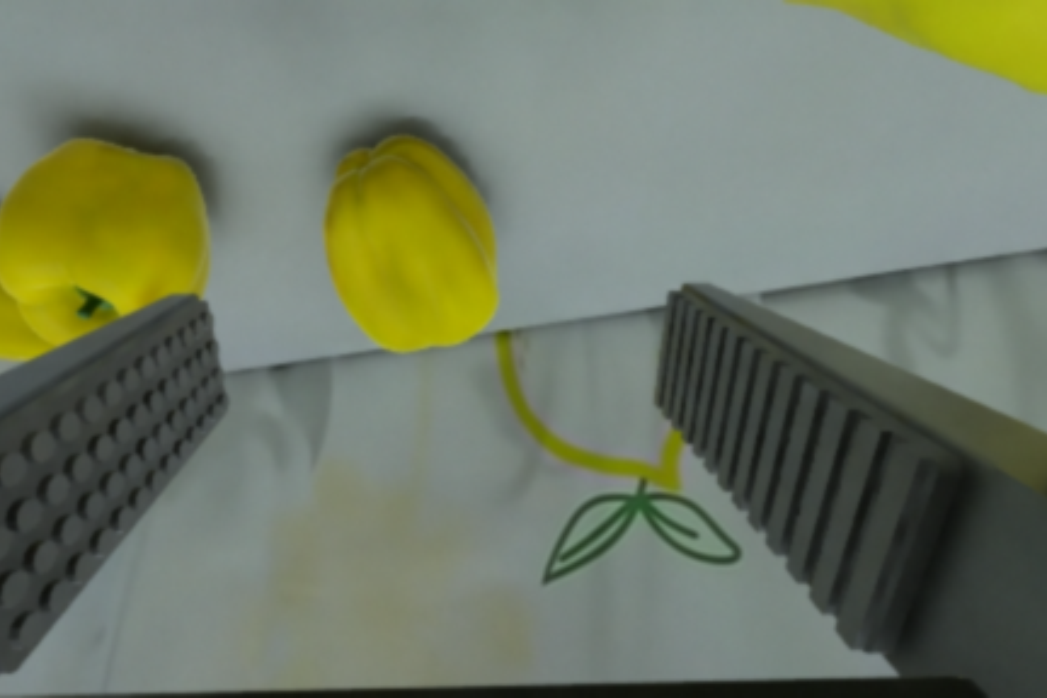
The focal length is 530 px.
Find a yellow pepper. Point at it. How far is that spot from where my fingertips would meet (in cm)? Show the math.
Where the fingertips would meet: at (442, 331), depth ≈ 10.6 cm
Yellow pepper: at (422, 287), depth ≈ 21.3 cm
Forward = object depth − fingertip depth = 21.3 − 10.6 = 10.7 cm
Right of the fingertips ≈ -0.9 cm
Down from the fingertips ≈ -2.1 cm
Straight-line distance = √(forward² + right² + down²) = √(10.7² + (-0.9)² + (-2.1)²) = 10.9 cm
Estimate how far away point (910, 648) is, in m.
0.048
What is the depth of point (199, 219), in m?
0.220
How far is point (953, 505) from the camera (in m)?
0.043
